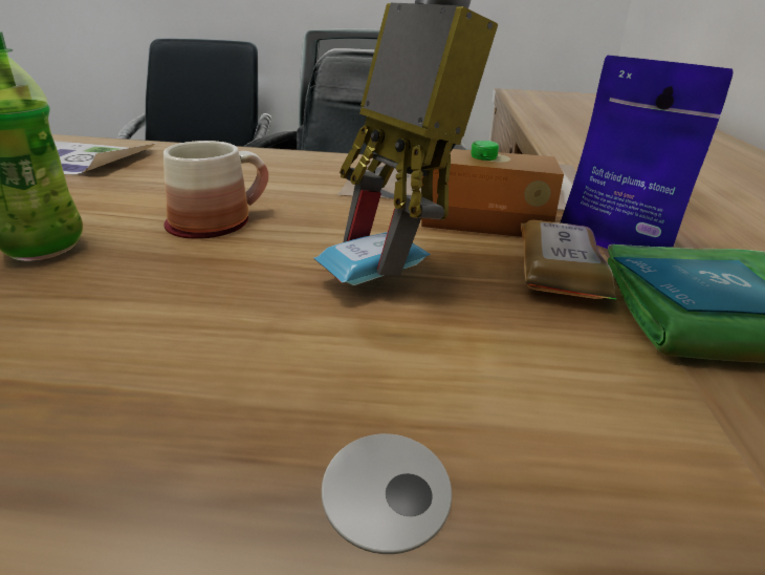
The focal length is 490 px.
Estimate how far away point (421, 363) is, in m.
0.348
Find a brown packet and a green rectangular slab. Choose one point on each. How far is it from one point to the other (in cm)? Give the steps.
Brown packet: pixel (549, 265), depth ~ 42.7 cm
Green rectangular slab: pixel (694, 336), depth ~ 35.0 cm
Gap across the image ~ 8.8 cm
Depth gap = 42.7 - 35.0 = 7.7 cm
Total distance = sqrt(gap across the image**2 + depth gap**2) = sqrt(8.8**2 + 7.7**2) = 11.7 cm
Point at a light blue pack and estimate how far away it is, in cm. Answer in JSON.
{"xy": [346, 261], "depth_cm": 40.7}
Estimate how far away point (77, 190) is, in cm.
61.8
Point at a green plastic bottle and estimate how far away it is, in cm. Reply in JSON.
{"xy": [17, 137], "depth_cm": 41.0}
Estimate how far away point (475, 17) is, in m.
0.351
